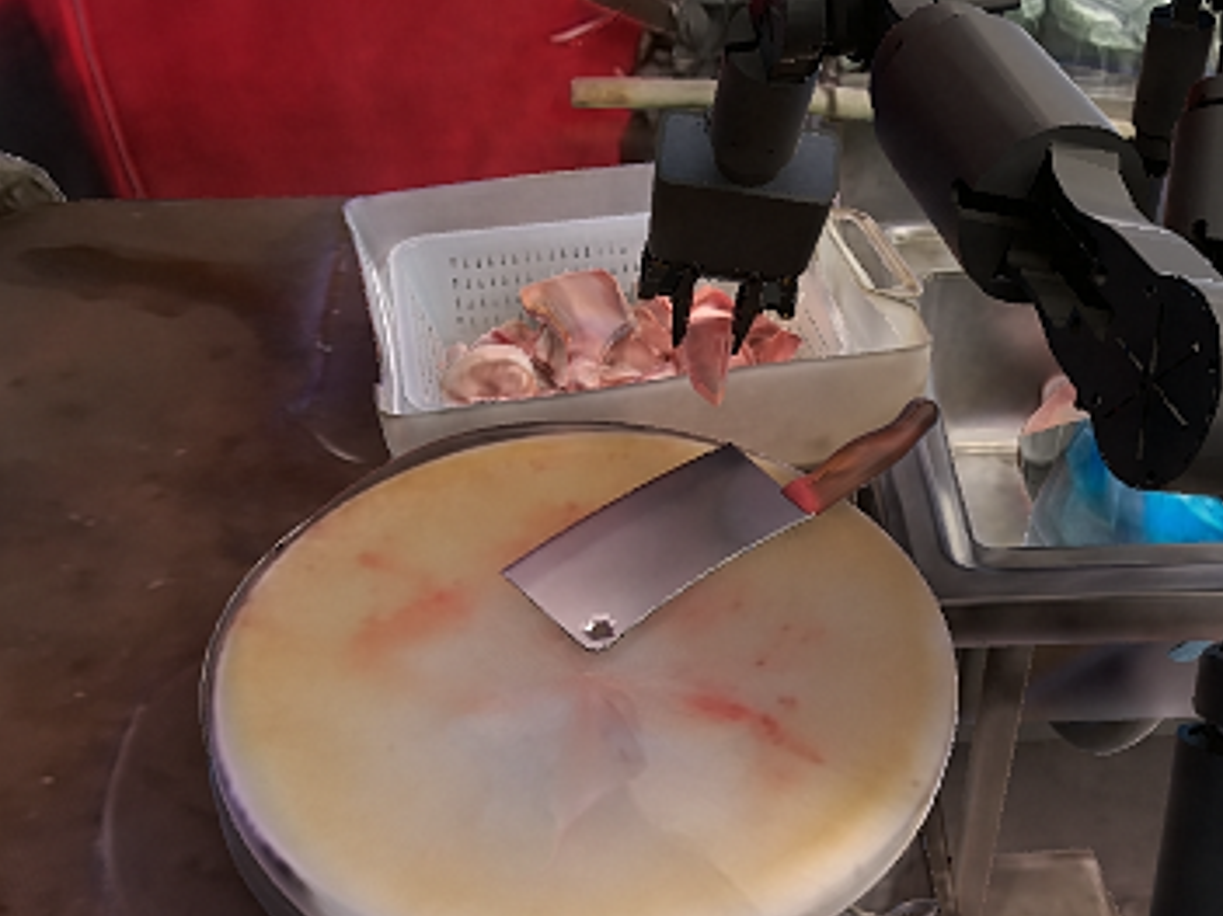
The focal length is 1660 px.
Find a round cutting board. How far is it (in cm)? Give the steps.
Location: (726, 761)
Edge pixels: (206, 715), (958, 715)
Apparent span = 958 − 206 = 752 px
True span ≈ 40.9 cm
Distance = focal length × true span ÷ apparent span = 1660 × 40.9 ÷ 752 = 90.3 cm
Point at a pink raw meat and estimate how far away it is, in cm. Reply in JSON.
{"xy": [583, 318], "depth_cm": 129.1}
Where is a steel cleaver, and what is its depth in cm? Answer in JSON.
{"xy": [604, 565], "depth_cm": 100.7}
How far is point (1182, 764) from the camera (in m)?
0.535
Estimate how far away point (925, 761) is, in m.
0.886
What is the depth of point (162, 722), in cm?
104.8
